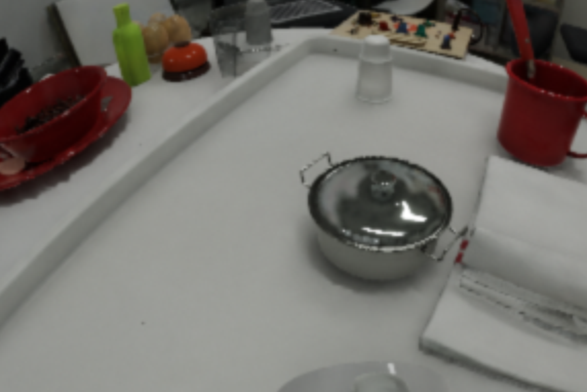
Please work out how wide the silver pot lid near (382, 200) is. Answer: 9.4 cm
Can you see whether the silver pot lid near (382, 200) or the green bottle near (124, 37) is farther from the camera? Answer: The green bottle
